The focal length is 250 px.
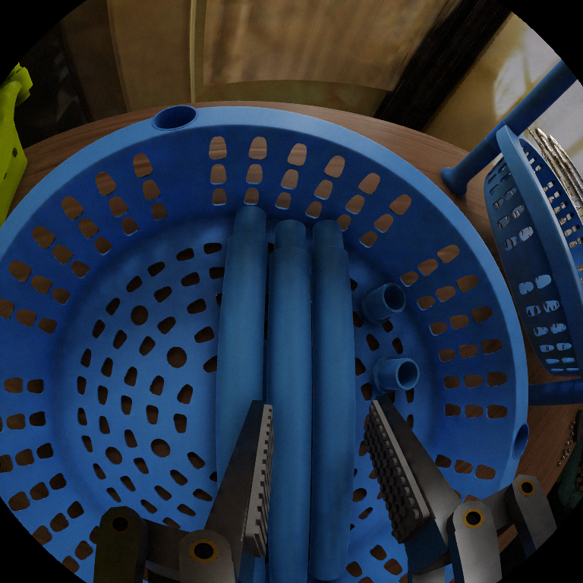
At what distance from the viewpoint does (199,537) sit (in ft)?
0.096

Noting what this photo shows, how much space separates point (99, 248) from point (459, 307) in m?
0.220

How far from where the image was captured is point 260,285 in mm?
115

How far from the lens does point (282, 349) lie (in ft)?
0.349

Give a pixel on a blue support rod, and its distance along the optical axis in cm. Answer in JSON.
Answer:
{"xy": [229, 410], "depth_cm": 9.3}

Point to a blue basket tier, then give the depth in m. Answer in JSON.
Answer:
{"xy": [184, 153], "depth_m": 0.093}

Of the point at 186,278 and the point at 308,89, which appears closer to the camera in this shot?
the point at 186,278

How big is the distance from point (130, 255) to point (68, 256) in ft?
0.175

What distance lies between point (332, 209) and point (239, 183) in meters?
0.054

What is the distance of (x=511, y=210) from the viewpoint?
12.6 cm

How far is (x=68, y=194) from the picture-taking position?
0.223 feet

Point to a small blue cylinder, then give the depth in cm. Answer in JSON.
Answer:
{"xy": [405, 369], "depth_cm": 12.4}

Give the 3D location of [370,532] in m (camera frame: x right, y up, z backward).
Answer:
(0.052, -0.158, -0.099)

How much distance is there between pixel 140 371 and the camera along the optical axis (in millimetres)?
106

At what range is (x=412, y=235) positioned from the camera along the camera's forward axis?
12.0 centimetres

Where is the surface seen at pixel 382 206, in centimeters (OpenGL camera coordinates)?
(4.8, 4.5, -11.7)

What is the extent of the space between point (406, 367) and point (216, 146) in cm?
20.2

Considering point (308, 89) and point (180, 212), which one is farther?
point (308, 89)

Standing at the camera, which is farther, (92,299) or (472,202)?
(472,202)

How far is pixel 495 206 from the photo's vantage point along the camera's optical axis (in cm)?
16.8
